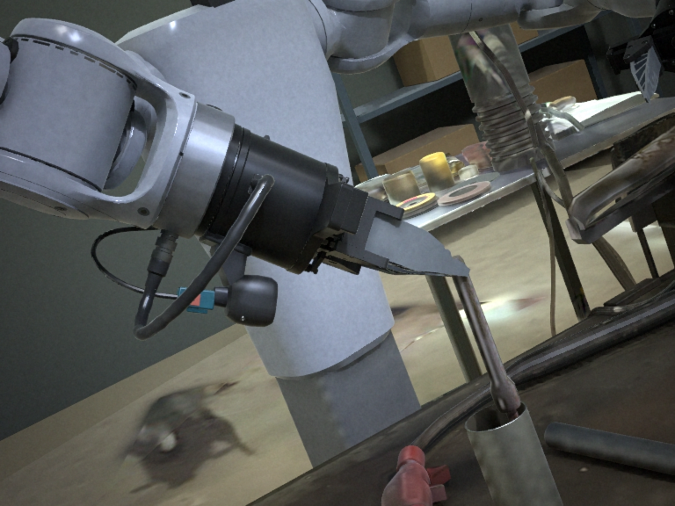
Operator: Tell me how far into the scene the red welding torch located at 397,493 sits, measured from the camera. Report lengths in centimetres. Number only.
Robot: 93.0
Operator: Tell me how far into the scene pixel 456,216 sits, measured from the camera. Report lengths in centimetres. Number only.
Robot: 237.0
Operator: Tell me how far into the scene the dark grey cable located at 632,323 sits, measured from the camera. Report lengths in centimetres. Number only.
Robot: 113.5
Operator: Tell me how far into the scene pixel 305,293 sits, measured from the camera. Report lengths in centimetres. Number only.
Robot: 127.5
Operator: Tell me how far into the scene pixel 156,211 sits, measured from the camera. Report lengths in centimetres. Number only.
Robot: 64.8
Operator: Tell me how far into the scene pixel 479,159 sits, measured from the camera. Report lengths in centimetres. Number only.
Robot: 267.2
Operator: Find the distance between the dark grey cable located at 632,323 and the red welding torch located at 397,493. Report lengths in centimetres. Number only.
Robot: 33.7
